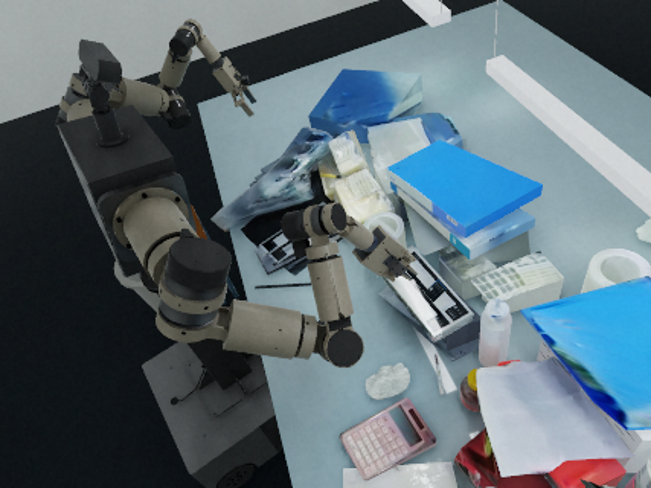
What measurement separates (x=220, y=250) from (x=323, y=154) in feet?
2.666

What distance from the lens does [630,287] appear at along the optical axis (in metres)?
1.021

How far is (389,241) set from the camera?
104.2 cm

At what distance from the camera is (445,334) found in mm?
1139

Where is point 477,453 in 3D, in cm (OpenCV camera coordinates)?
(29.8, 41.0, 99.3)

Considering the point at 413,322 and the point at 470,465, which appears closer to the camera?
the point at 470,465

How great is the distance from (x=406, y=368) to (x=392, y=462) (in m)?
0.213

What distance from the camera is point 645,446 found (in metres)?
0.872

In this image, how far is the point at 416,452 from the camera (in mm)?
1065

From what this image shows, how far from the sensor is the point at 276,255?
1.513 m

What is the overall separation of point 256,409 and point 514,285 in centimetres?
96.7

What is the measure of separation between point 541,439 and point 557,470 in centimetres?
5.8

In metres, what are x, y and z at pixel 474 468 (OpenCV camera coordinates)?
(0.288, 0.433, 0.978)

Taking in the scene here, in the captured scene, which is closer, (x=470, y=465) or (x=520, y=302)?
(x=470, y=465)

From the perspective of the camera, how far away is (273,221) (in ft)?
5.365

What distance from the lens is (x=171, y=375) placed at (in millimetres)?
1878

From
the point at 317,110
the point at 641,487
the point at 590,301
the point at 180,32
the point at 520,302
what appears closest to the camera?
the point at 641,487
